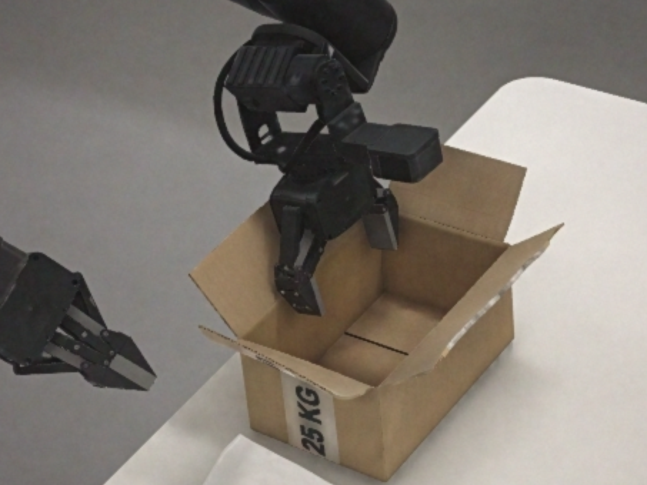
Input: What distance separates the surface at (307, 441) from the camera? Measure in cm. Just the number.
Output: 159
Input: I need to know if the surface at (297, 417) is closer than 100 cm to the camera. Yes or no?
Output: No
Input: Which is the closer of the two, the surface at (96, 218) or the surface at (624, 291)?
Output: surface at (624, 291)
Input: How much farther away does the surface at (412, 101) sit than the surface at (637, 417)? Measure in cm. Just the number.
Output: 194
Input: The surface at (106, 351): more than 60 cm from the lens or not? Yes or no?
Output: Yes
